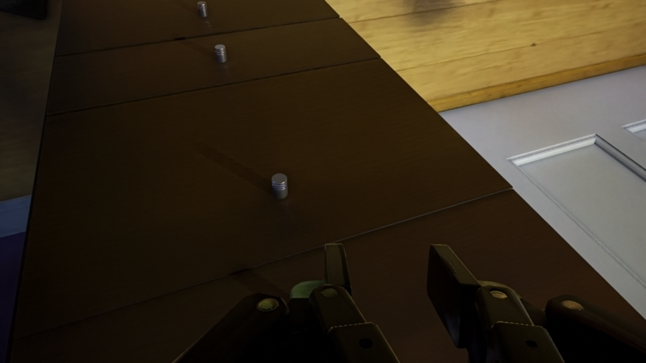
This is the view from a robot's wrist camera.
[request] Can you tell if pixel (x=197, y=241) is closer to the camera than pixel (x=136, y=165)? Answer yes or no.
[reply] yes
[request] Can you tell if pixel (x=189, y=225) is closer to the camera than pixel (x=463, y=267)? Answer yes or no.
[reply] no
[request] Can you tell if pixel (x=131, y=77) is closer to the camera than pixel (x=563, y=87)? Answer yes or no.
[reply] yes
